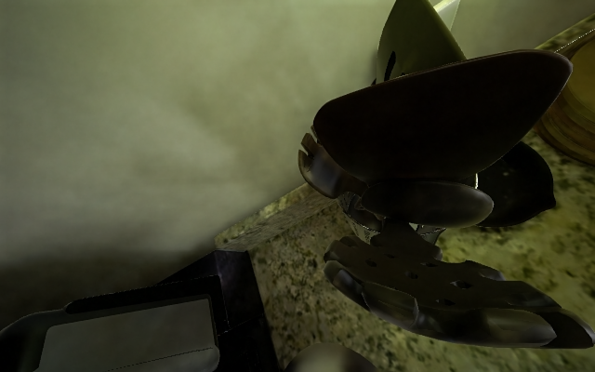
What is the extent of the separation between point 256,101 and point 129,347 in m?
0.234

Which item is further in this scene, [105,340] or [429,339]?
[429,339]

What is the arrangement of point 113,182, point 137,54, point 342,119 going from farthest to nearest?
1. point 113,182
2. point 137,54
3. point 342,119

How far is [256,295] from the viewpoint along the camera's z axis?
339mm

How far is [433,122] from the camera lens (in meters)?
0.061

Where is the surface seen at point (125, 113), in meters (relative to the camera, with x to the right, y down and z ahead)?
(-0.117, -0.049, 0.122)

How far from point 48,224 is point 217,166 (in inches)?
6.34

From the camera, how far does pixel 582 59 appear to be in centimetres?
23.6

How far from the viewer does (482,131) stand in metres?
0.061

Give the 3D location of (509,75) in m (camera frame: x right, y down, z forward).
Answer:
(0.054, -0.028, 0.046)

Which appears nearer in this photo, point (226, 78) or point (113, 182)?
point (226, 78)

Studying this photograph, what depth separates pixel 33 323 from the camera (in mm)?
120

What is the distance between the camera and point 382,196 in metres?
0.119

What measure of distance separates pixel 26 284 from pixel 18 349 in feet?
0.686

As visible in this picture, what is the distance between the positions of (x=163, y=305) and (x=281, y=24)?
0.905 ft

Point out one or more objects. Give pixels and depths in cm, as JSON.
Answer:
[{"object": "dark utensil", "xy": [464, 132], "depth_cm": 6.2}, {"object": "black utensil", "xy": [399, 278], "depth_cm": 7.3}, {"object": "round brown kitchenware", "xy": [575, 154], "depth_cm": 25.3}]

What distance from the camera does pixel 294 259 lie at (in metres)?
0.350

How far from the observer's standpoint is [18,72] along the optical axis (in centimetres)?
9.0
